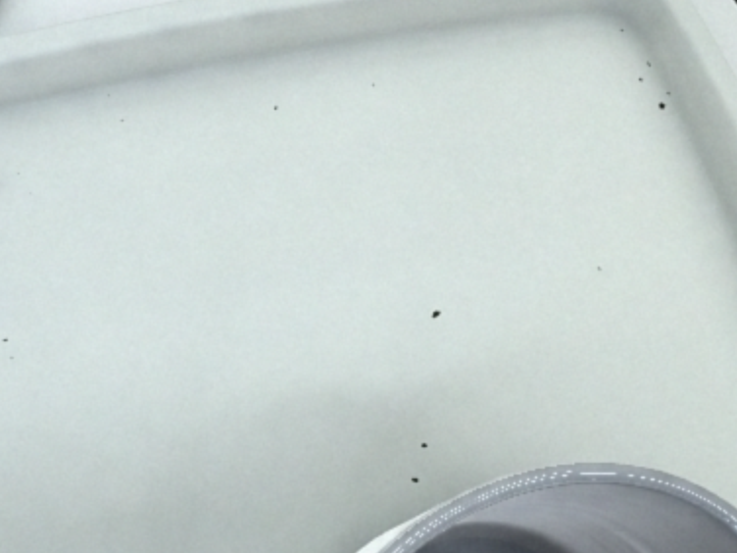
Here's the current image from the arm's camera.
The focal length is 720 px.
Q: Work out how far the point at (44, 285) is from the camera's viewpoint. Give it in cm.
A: 21.9 cm
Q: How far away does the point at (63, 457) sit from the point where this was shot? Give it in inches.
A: 7.8 in
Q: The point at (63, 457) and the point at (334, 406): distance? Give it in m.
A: 0.083 m
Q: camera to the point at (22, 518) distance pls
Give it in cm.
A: 19.1 cm
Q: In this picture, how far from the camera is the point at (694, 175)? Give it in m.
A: 0.247 m
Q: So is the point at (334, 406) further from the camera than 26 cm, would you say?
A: no
